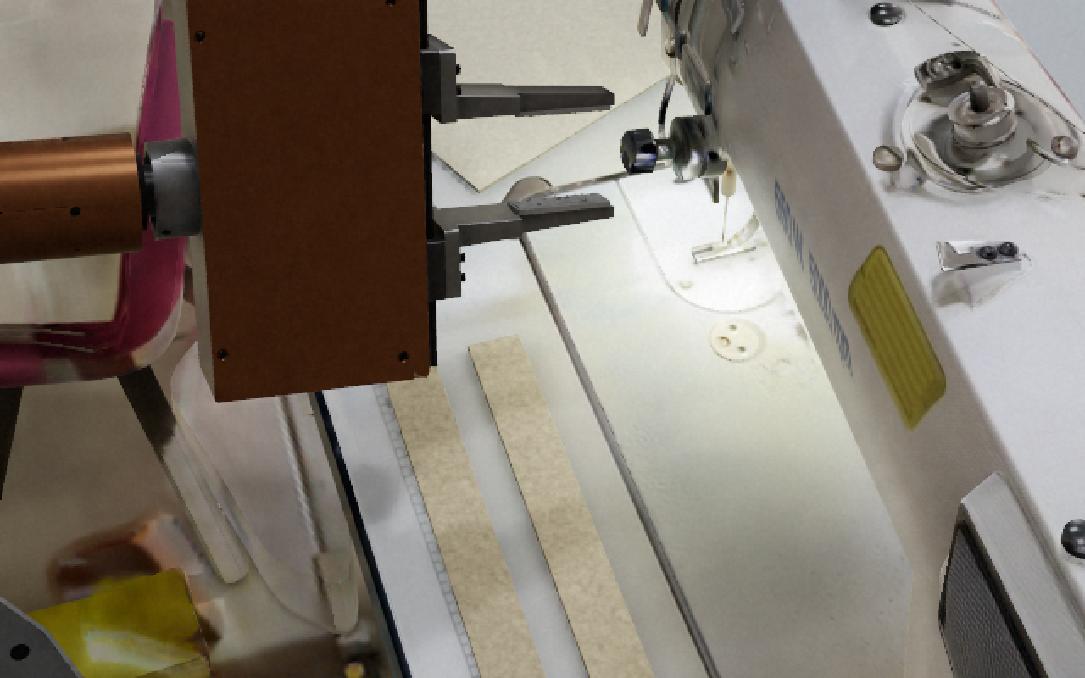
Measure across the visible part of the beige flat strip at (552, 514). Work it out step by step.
Physical span ≈ 2.4 cm
Endpoints: (532, 522), (584, 502)
Span in pixels = √((584 − 532)² + (522 − 502)²) = 56 px
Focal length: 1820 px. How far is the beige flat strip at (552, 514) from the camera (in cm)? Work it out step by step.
Distance from the camera = focal length × physical span / span in pixels = 1820 × 2.4 / 56 = 78.0 cm
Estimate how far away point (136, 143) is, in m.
1.35
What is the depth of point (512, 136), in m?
0.89
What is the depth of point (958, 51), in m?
0.59
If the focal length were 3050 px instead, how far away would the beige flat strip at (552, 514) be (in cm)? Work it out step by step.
Distance from the camera = focal length × physical span / span in pixels = 3050 × 2.4 / 56 = 130.7 cm
